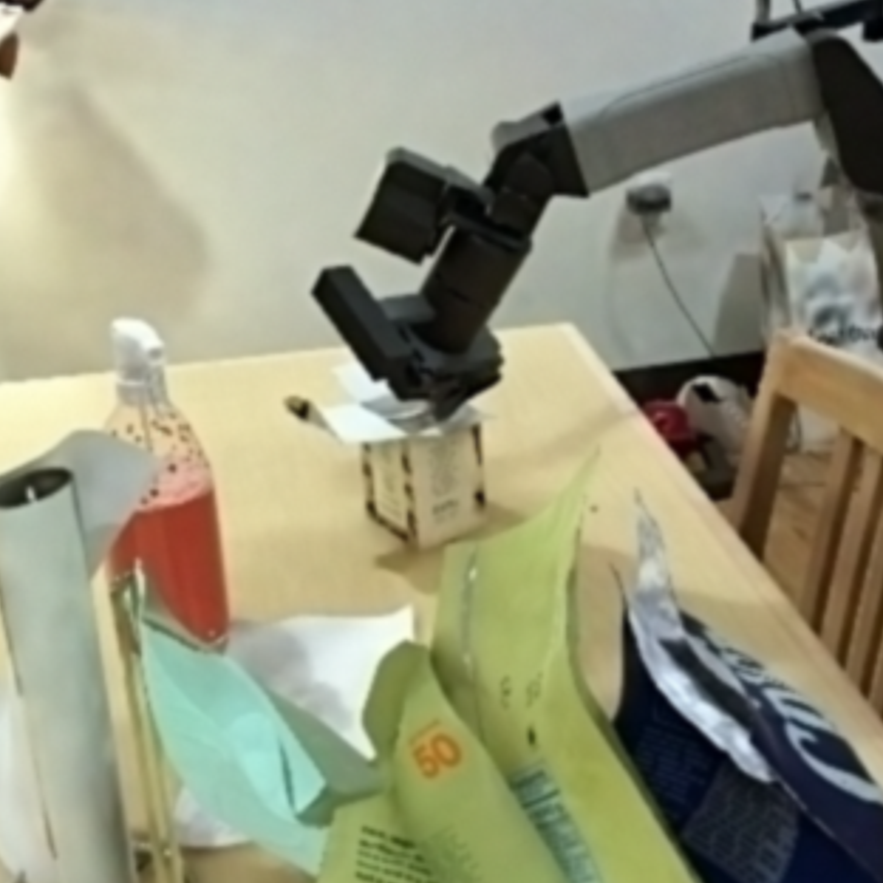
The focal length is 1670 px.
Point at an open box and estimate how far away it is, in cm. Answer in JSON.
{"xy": [420, 476], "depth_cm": 135.1}
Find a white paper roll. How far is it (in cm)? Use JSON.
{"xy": [94, 482], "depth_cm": 99.6}
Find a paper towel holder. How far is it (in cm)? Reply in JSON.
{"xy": [117, 584], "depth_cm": 84.3}
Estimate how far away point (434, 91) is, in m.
3.036
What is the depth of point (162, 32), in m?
2.815
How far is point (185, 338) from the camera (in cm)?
306.0
